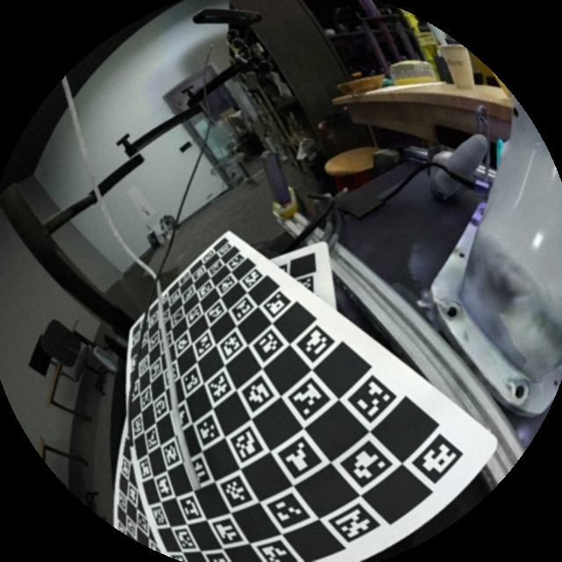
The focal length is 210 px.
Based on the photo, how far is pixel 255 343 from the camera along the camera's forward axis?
11.6 cm

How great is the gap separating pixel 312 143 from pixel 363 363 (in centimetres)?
179.1

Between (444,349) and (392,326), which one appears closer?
(444,349)

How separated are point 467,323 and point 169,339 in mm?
238

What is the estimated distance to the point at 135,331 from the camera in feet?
0.709

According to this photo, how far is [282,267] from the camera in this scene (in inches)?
6.14

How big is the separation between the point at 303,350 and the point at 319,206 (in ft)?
0.708

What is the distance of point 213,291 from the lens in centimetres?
17.6

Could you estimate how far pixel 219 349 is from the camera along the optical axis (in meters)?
0.127

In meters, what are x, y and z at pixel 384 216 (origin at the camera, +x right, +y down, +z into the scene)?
(0.126, -0.079, 0.220)

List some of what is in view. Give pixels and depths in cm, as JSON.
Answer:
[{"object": "wicker basket", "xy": [366, 84], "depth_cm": 48.3}, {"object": "yellow container", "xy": [396, 81], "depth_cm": 47.7}]

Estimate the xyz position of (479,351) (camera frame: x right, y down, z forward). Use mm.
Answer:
(125, 44, 80)

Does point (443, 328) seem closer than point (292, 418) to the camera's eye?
No

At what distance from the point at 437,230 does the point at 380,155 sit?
0.923 feet

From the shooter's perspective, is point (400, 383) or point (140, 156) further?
point (140, 156)

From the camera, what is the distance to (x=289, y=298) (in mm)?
127

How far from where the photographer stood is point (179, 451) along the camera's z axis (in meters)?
0.085

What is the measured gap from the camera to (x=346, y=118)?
3.891 ft
